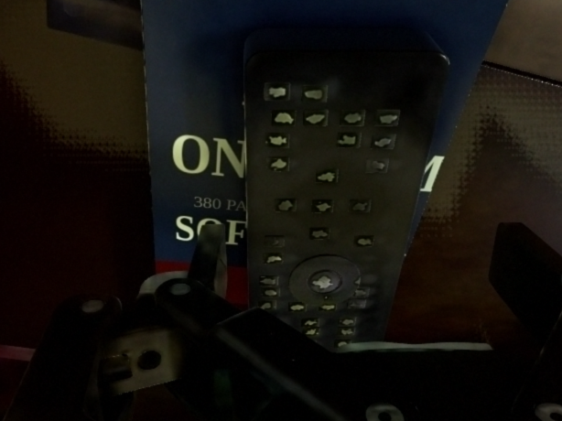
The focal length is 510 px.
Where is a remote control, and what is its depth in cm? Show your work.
Location: (322, 153)
Edge pixels: (246, 190), (419, 190)
Apparent size = 419 − 246 = 173 px
True size ≈ 5.7 cm
Distance from the camera = focal length × true size ÷ apparent size = 510 × 5.7 ÷ 173 = 16.8 cm
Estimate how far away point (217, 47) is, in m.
0.156
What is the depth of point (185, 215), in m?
0.200
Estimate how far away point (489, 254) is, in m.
0.260
